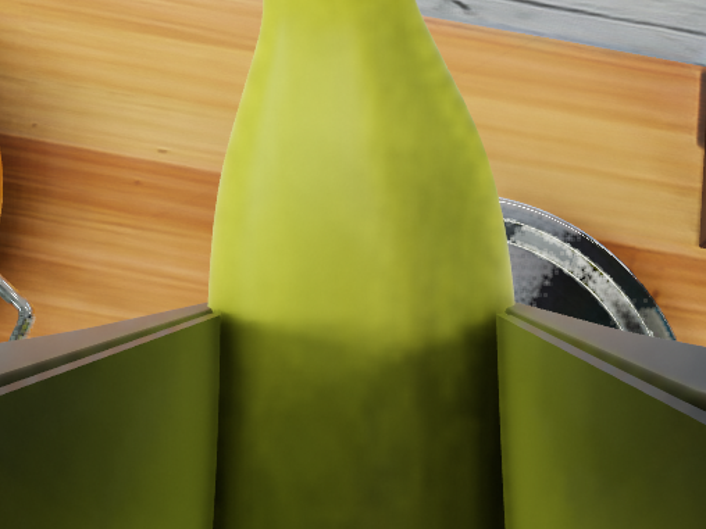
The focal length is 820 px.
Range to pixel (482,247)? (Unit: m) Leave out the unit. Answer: 0.075
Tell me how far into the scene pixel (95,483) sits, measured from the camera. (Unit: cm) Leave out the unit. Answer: 4.9
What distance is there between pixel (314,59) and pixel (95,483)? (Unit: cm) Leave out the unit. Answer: 3.8
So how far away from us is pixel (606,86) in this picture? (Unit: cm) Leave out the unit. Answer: 19.5
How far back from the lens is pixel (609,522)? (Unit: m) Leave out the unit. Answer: 0.044
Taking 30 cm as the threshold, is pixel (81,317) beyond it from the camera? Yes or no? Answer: No.
